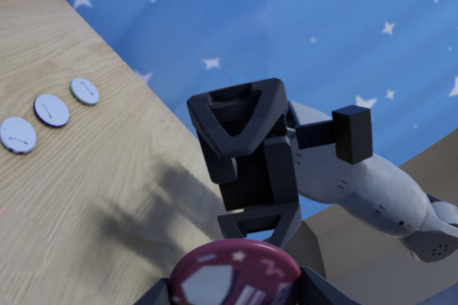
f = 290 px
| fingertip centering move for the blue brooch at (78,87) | 0.202 m left, then 0.059 m up |
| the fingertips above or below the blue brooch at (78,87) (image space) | below |
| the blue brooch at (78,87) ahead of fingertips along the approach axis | 0.285 m |
